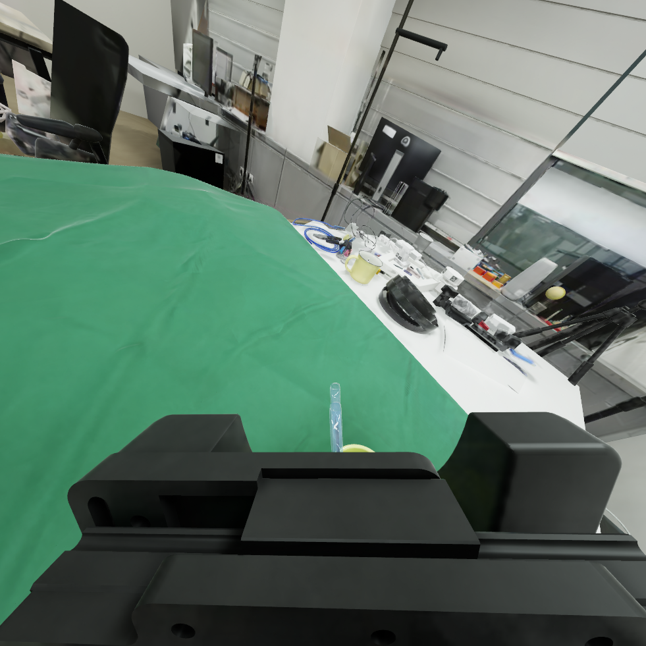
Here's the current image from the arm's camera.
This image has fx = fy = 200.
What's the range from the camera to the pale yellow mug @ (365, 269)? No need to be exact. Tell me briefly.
The distance between the lens and the pale yellow mug @ (365, 269) is 68 centimeters.
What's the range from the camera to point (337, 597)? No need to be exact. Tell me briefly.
The distance between the lens and point (337, 597) is 2 centimeters.
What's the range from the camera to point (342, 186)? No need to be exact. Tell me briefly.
The distance between the lens and point (342, 186) is 167 centimeters.
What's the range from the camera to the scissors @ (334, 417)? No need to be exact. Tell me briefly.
The distance between the lens and the scissors @ (334, 417) is 15 centimeters.
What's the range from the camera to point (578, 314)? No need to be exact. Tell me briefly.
The distance between the lens and point (578, 314) is 110 centimeters.
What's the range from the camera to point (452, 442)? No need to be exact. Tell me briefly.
The distance between the lens and point (452, 442) is 37 centimeters.
